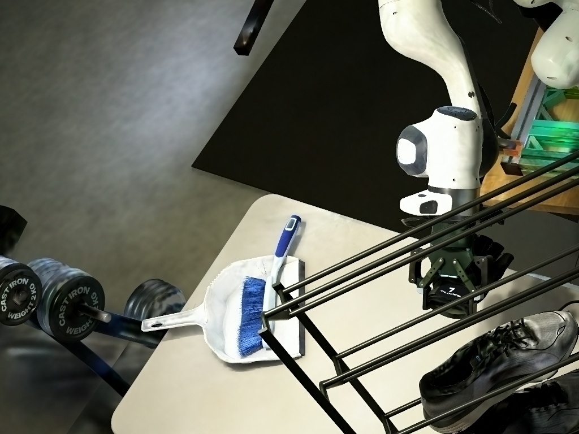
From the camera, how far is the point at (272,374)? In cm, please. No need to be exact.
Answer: 299 centimetres from the camera.
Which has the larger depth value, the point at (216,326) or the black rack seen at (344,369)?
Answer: The point at (216,326), I'd say.
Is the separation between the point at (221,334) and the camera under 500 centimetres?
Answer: yes
